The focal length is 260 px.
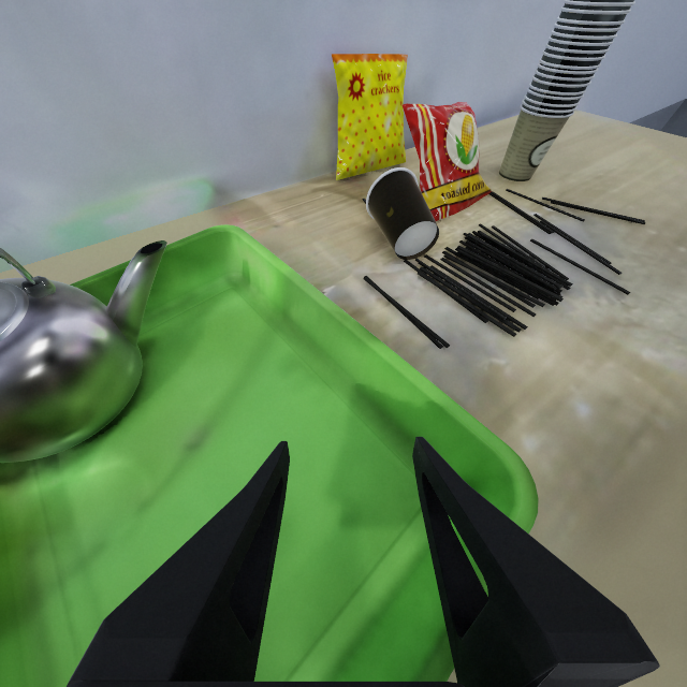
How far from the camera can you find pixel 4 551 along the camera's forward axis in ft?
0.511

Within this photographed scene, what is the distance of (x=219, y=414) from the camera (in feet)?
0.691

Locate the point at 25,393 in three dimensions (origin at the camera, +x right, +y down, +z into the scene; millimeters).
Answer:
(-178, 28, 148)

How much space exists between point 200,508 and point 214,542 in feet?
0.436

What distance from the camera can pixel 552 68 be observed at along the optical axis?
343 mm

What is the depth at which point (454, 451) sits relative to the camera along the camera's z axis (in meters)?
0.170

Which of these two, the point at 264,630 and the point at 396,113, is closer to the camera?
the point at 264,630

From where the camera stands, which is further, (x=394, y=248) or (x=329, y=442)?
(x=394, y=248)

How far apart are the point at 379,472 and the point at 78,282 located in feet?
0.962

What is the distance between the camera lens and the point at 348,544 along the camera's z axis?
0.163 m

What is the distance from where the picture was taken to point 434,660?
0.336 ft

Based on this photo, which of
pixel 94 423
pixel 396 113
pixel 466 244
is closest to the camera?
pixel 94 423

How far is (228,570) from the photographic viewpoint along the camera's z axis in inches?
2.57

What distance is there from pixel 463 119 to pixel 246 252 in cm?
33.2

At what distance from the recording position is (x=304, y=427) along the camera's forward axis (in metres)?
0.205

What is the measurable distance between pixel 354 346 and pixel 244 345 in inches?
4.47

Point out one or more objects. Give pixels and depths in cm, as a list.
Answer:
- red snack bag [443,150]: 34.7 cm
- dark paper cup [393,189]: 30.5 cm
- yellow snack bag [371,106]: 39.7 cm
- steel kettle [42,411]: 15.5 cm

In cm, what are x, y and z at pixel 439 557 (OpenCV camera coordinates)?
(3.5, 7.9, 9.7)
